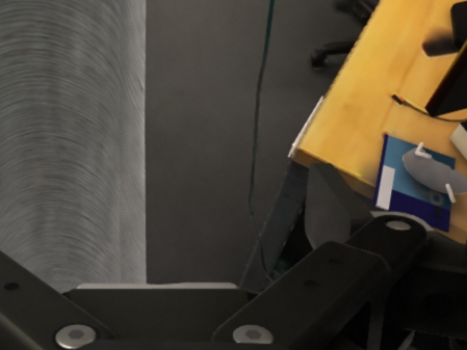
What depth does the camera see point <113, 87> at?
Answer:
Depth: 33.0 cm.
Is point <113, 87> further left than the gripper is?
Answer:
Yep
